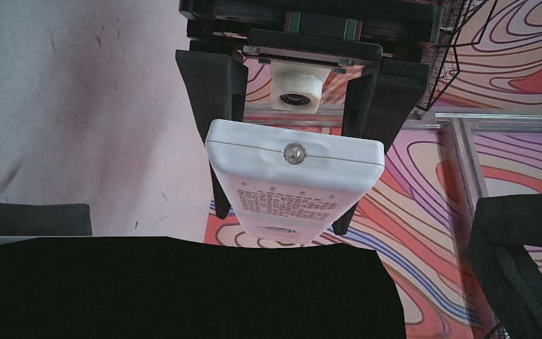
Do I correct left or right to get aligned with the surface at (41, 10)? My answer: left.
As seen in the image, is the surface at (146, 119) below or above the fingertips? In the image, the surface at (146, 119) is above the fingertips.
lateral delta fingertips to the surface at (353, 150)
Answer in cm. Something like 2.0 centimetres to the right.
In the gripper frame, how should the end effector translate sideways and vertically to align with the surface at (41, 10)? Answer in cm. Move 13.1 centimetres to the left and 6.6 centimetres up.
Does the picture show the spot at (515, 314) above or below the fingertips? In the picture, the spot at (515, 314) is below the fingertips.
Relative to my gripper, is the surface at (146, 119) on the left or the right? Left, judging by the image.
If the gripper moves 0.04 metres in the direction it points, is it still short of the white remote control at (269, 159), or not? No.
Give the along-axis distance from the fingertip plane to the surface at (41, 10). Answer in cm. Around 15.6 centimetres to go.
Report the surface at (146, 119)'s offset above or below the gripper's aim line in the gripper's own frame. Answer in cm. Go 1.6 centimetres down.
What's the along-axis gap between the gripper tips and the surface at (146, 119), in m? Roughly 0.303 metres ahead of the tips.
